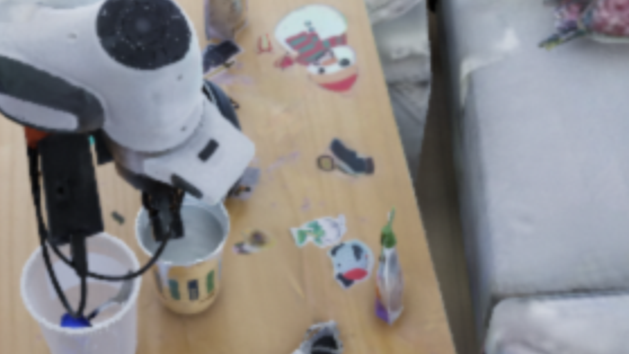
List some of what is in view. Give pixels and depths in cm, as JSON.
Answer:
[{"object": "pouch", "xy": [384, 303], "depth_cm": 144.9}]

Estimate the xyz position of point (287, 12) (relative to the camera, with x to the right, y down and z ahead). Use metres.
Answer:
(-0.034, -0.209, 1.735)

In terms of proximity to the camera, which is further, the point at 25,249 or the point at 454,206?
the point at 454,206

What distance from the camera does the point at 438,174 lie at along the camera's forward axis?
2.750 meters

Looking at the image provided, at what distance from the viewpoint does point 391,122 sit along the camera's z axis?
5.363ft

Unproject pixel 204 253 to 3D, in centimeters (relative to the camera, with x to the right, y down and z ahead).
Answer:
(-12.0, 8.4, 149.1)

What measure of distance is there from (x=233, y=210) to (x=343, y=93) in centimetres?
21.7

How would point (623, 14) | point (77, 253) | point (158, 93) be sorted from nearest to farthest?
point (158, 93) < point (77, 253) < point (623, 14)

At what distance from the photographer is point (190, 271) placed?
4.552 ft

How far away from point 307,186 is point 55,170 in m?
0.472

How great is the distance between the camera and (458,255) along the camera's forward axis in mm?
2638

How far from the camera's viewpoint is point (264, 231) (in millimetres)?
1538

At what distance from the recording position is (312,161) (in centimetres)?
159.8

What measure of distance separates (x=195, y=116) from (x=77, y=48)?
0.133 m

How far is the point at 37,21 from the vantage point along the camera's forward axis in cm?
103.8

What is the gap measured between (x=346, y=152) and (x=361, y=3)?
24.0cm

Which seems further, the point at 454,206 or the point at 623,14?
the point at 454,206

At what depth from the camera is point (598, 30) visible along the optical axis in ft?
7.834
